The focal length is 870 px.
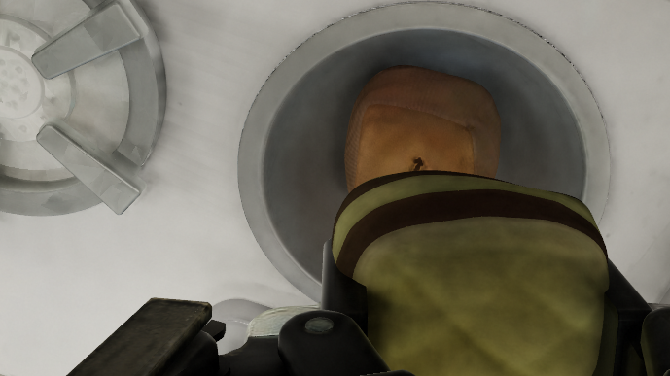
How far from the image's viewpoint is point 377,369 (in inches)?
4.47

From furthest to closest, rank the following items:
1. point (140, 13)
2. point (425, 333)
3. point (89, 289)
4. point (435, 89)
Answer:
1. point (89, 289)
2. point (435, 89)
3. point (140, 13)
4. point (425, 333)

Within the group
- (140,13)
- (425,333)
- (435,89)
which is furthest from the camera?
(435,89)

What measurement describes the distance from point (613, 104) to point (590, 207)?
4.8 cm

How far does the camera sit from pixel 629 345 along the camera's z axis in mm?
135

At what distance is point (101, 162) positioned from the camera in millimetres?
372

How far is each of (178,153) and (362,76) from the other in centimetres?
9.7

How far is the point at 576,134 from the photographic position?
1.240 ft

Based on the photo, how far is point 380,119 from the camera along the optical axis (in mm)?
391

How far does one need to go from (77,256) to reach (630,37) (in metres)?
0.27

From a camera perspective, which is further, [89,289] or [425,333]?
[89,289]

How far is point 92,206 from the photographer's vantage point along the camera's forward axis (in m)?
0.40

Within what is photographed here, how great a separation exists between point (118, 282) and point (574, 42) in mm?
243

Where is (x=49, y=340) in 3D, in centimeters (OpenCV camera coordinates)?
(-14.9, 8.0, 45.5)

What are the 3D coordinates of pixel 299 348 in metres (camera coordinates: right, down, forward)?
(-0.005, 0.022, 0.120)

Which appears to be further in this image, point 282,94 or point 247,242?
point 247,242

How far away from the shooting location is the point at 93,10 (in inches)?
13.63

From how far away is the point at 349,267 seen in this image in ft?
0.49

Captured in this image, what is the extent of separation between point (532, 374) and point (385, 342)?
0.03 metres

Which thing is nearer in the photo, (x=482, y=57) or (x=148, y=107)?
(x=148, y=107)

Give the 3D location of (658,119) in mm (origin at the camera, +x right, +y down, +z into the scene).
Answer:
(137, -29, 368)

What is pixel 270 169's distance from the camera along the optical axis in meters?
0.41

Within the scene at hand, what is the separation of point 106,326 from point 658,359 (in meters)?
0.37
